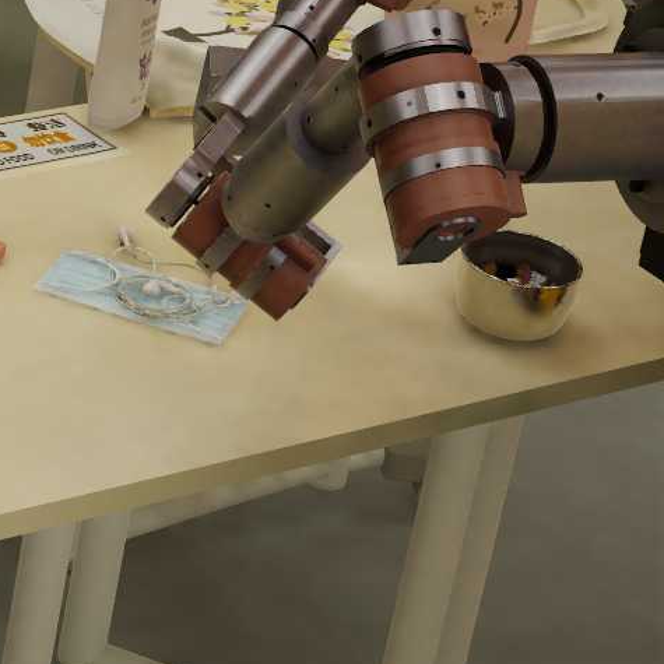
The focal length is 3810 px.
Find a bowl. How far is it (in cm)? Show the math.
Location: (531, 305)
Opposite edges: (457, 270), (574, 299)
Apparent size = sqrt((574 - 457)^2 + (299 - 270)^2) = 121 px
Physical size: about 10.6 cm
Depth = focal length * physical size / apparent size = 3810 * 10.6 / 121 = 333.8 cm
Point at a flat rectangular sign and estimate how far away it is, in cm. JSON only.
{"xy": [69, 141], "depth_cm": 362.2}
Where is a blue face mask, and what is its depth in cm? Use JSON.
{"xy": [63, 274], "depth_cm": 337.8}
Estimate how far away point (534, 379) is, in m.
3.33
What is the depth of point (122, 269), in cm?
340.2
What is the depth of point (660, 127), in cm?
275.0
